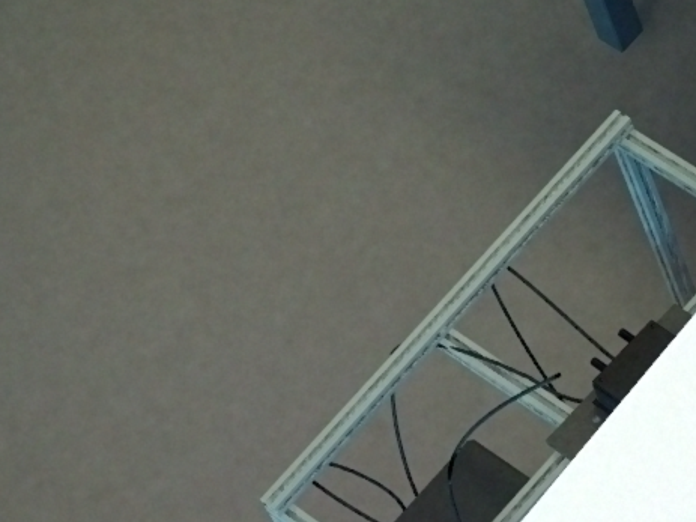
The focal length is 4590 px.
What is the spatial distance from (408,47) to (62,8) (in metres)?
0.46

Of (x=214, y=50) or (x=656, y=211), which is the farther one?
(x=214, y=50)

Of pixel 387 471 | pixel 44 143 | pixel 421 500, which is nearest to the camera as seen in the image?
pixel 421 500

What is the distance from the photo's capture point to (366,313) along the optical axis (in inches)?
208.57

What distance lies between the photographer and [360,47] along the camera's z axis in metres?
5.50

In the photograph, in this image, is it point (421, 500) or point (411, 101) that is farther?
point (411, 101)

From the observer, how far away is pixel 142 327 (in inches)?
211.40

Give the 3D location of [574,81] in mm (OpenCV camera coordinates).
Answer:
(267, -210, 5391)

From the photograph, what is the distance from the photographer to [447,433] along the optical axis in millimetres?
5184

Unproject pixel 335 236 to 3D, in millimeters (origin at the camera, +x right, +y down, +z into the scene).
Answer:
(-14, -28, 5365)

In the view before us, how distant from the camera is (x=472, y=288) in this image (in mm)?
4551

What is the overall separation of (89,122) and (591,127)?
62.8 cm

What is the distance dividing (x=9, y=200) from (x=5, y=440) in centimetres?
33.3

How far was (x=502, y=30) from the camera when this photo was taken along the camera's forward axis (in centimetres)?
545.7

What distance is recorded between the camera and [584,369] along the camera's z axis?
518.1 cm

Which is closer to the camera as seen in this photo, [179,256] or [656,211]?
[656,211]

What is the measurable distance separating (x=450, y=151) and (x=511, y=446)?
0.41 meters

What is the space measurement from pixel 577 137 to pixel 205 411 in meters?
0.54

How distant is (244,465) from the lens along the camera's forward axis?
523.2cm

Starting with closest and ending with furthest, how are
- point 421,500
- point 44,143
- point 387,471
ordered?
point 421,500 < point 387,471 < point 44,143

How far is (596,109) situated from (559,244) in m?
0.19

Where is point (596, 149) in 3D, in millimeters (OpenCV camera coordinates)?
(249, -111, 4599)

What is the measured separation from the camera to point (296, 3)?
18.237 feet
